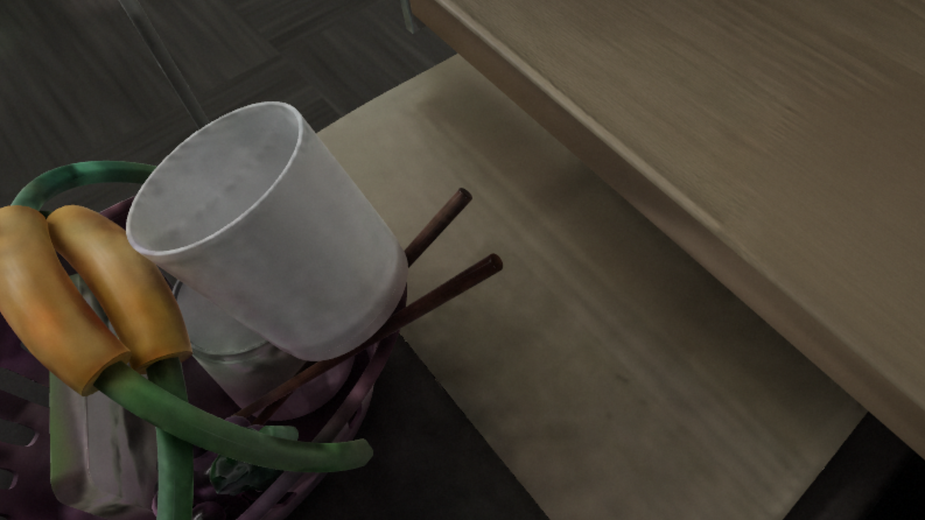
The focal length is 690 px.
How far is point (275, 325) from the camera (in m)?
0.249
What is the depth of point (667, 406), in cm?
36.1
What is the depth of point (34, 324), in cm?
20.0
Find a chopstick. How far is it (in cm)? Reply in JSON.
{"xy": [434, 299], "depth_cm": 26.5}
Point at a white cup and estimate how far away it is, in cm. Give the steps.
Pixel: (263, 184)
Edge pixels: (173, 150), (397, 304)
Apparent size = sqrt((397 - 173)^2 + (304 - 150)^2) = 272 px
Physical size: about 10.3 cm
Distance from the camera = focal length * physical size / apparent size = 690 * 10.3 / 272 = 26.1 cm
